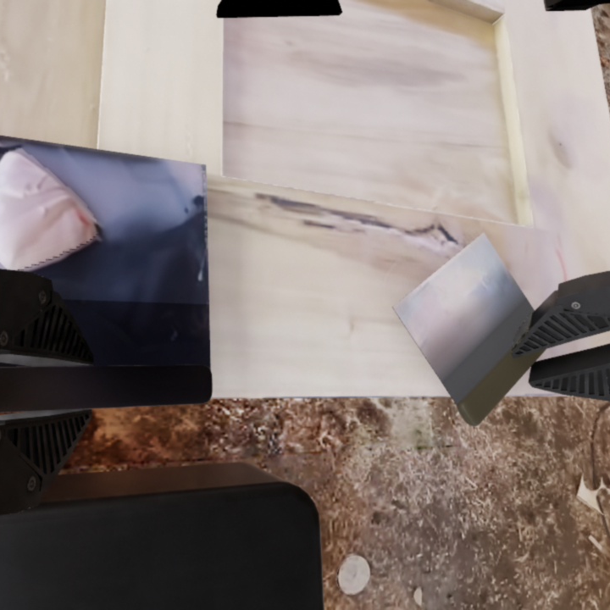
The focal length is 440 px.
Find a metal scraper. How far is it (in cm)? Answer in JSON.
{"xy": [447, 326], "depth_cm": 29.8}
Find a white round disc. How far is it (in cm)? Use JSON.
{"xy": [358, 567], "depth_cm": 102.0}
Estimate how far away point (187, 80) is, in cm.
28.4
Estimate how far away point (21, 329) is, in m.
0.143
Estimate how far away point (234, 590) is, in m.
0.625
